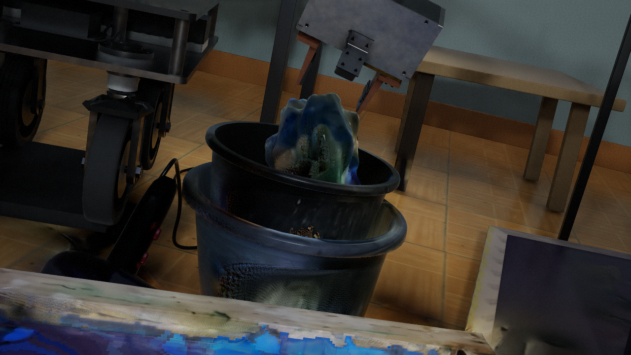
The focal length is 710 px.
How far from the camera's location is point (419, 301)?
1.17 m

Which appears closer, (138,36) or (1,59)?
(138,36)

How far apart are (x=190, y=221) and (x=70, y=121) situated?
0.61 metres

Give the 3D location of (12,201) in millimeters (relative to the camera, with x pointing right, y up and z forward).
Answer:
(-492, -40, 1157)

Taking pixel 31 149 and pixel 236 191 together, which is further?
pixel 31 149

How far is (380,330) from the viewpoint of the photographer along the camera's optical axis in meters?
0.77

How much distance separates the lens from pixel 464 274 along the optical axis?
131.6 cm

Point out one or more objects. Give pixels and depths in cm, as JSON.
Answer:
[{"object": "black flex", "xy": [177, 176], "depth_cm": 105.0}, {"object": "low stool", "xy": [536, 81], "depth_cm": 171.4}]

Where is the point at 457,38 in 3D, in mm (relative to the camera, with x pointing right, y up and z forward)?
(496, 487, 2493)

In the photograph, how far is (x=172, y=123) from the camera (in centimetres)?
190.4

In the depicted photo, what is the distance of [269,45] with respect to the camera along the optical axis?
103.36 inches

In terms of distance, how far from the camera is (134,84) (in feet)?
3.63

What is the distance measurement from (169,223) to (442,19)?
26.68 inches

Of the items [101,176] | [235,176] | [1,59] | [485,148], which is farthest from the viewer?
[485,148]

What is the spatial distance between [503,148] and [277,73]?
3.042 ft

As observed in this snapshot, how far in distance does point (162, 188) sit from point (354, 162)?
0.25 metres

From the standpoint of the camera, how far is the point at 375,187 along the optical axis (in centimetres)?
84.5

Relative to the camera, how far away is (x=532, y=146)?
2.08 m
